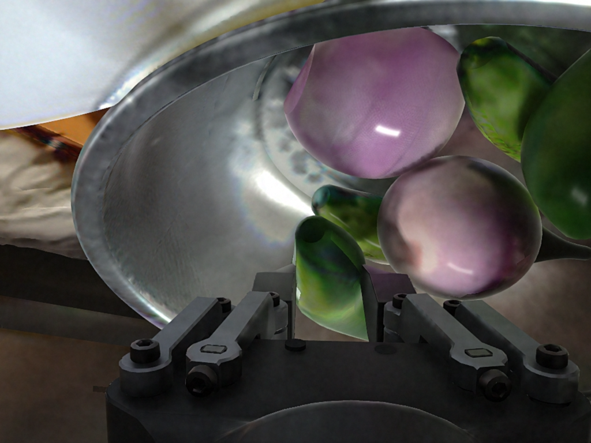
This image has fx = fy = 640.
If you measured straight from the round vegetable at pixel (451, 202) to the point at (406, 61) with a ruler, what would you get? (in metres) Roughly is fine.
0.07 metres or so.
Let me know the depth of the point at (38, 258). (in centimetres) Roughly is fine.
The camera is 48 centimetres from the point at (38, 258).
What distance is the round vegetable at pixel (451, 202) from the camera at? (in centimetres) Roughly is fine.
Somewhere near 30 centimetres.
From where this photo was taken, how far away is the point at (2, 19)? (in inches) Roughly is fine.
About 7 inches.
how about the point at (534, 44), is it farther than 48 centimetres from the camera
No.
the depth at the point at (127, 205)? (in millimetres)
Roughly 297 millimetres.
